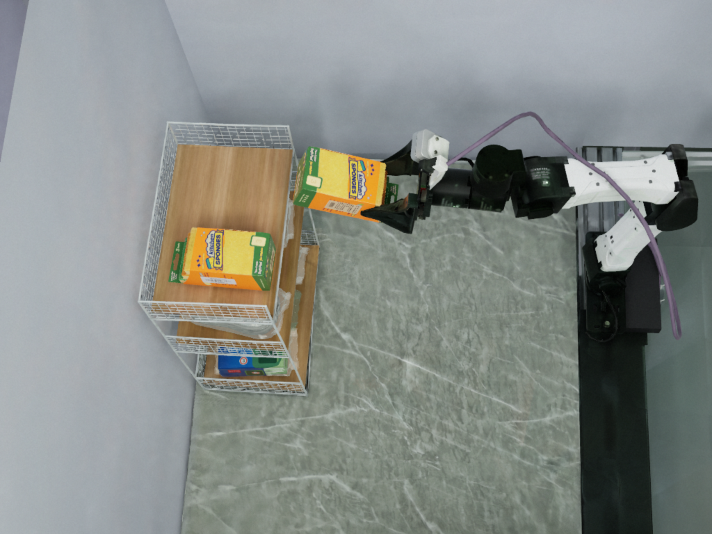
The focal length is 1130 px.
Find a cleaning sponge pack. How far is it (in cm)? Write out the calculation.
Pixel: (348, 174)
Endpoints: (340, 214), (353, 155)
Apparent size = sqrt((353 - 340)^2 + (214 - 155)^2) = 60 px
Actual size: about 9.3 cm
Depth = focal length * actual size / apparent size = 1130 * 9.3 / 60 = 175.2 cm
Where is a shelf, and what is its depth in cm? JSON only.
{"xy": [252, 185], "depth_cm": 179.5}
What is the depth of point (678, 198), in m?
1.683
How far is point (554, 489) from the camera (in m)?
2.000
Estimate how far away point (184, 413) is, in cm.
204.9
